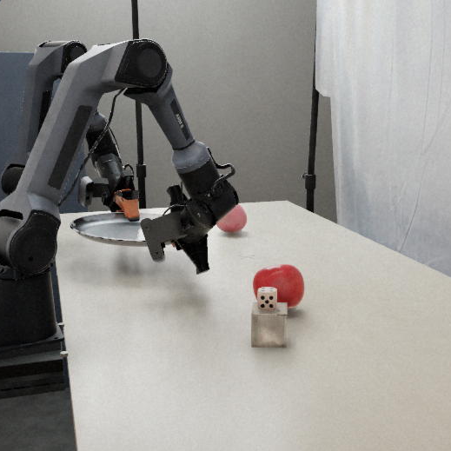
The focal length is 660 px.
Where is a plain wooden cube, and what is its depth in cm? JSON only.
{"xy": [271, 326], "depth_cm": 88.6}
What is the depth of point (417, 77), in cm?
140.5
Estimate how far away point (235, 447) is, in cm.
65.1
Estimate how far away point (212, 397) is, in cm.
75.3
